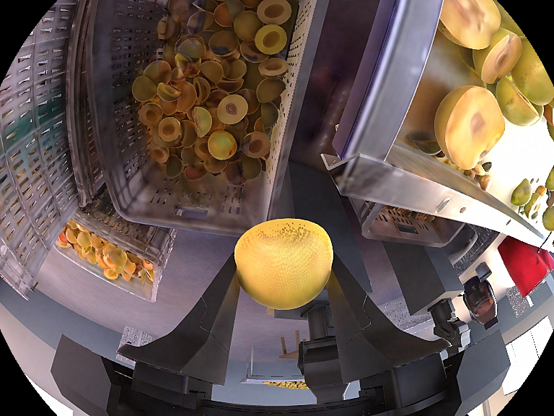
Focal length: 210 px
larger camera distance the halved fruit at column 459, row 132 or pixel column 219, row 322:
The halved fruit at column 459, row 132
real distance pixel column 231, row 266 to the halved fruit at column 459, row 132:
17.4 centimeters
depth gap pixel column 224, row 232 vs pixel column 327, row 254:
31.9 centimeters
pixel column 187, row 374 depth (from camera):
4.6 centimeters
distance from pixel column 187, row 374 to pixel column 224, row 232:
37.7 centimeters
direct distance pixel column 317, row 365–pixel column 181, row 84:
56.3 centimeters
